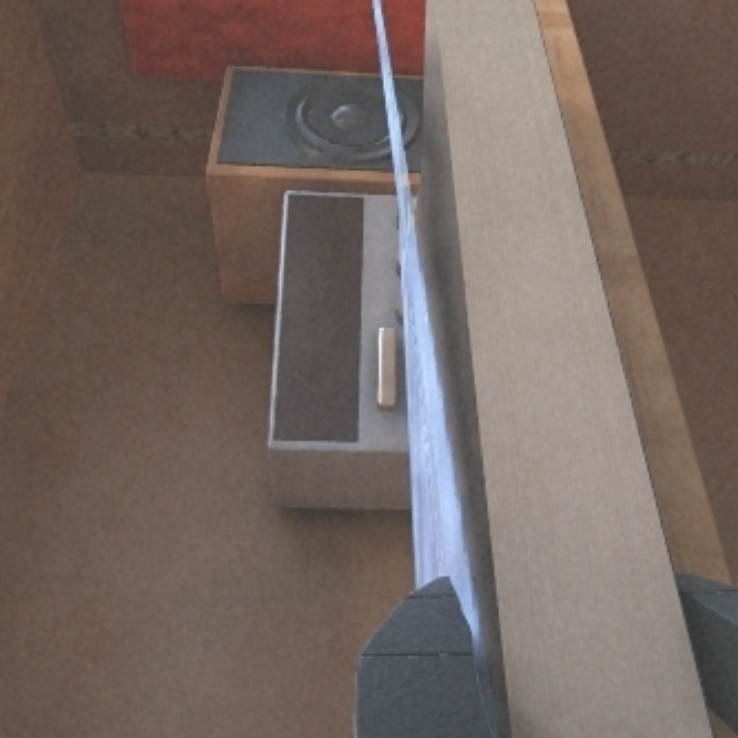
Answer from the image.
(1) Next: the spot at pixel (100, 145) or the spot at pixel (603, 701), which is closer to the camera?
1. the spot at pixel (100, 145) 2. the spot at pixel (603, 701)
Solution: 2.
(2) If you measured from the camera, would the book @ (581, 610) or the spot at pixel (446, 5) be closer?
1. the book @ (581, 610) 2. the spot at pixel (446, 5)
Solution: 1.
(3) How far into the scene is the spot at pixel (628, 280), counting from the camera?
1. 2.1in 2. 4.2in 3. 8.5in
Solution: 3.
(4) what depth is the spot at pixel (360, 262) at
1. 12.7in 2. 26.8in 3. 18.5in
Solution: 3.
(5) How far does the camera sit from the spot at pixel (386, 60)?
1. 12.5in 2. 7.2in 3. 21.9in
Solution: 2.
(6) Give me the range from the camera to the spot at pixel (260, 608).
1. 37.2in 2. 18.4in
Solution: 2.
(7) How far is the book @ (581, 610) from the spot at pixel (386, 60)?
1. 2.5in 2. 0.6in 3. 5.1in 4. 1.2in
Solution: 3.
